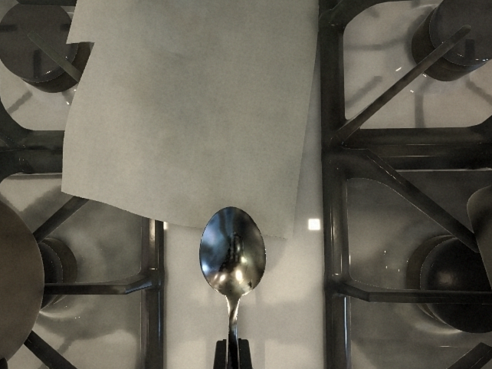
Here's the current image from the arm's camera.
Prompt: how much to nudge the hand left or right for the burner grate seen at <342, 166>
(Unit: centimeters) Roughly is fine. Format: JSON Positive means left.
Response: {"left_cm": -9}

Prompt: How long is a straight line from the fingertips to the white sheet seen at <202, 111> (centimeters)? Roughly is fine. Format: JSON
Response: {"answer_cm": 19}

Prompt: What's the approach-axis offset to the grate seen at <342, 132> from the fingertips (centimeters)? Roughly is fine. Format: JSON
Response: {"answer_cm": 2}

Prompt: Looking at this photo, what's the depth of the burner grate seen at <342, 166> (centimeters)? Roughly is fine. Format: JSON
Response: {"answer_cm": 14}

